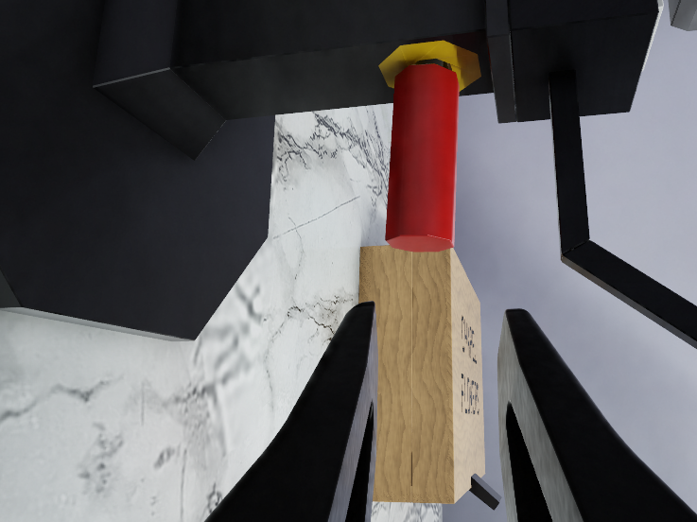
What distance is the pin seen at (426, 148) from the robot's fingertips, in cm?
4.8 centimetres.
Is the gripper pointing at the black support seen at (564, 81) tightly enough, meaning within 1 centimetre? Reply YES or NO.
NO.
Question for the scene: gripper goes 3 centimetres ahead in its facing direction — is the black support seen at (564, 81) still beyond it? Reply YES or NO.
YES.
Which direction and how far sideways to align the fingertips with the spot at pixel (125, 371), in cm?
8.0 centimetres left.
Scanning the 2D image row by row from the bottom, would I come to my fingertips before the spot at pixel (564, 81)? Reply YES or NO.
YES.
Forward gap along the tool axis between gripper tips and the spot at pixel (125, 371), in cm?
2.7 centimetres.
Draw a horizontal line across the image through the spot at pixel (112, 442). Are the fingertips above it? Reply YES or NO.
YES.
